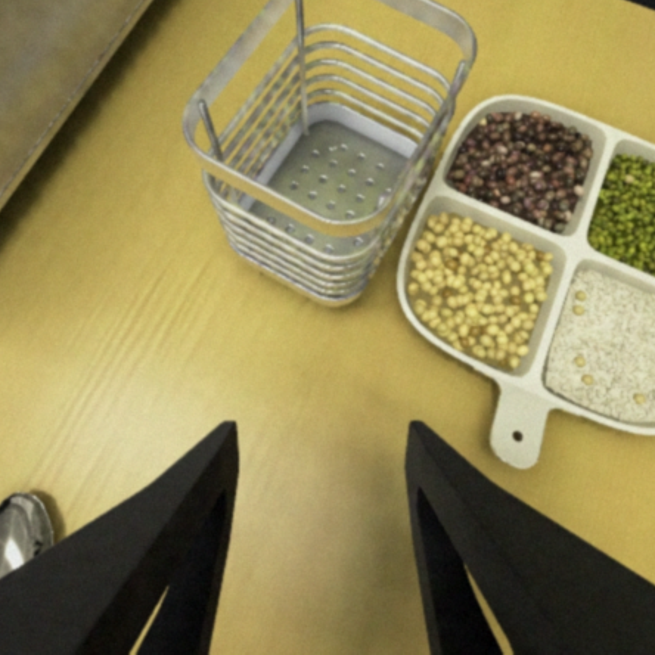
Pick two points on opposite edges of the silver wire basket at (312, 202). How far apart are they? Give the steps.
True size ≈ 9.7 cm
Opposite edges: (217, 64), (427, 179)
Size in pixels = √((427 − 217)² + (179 − 64)²) = 239 px
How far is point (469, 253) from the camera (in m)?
0.255
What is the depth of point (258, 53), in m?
0.296
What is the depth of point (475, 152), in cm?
26.5
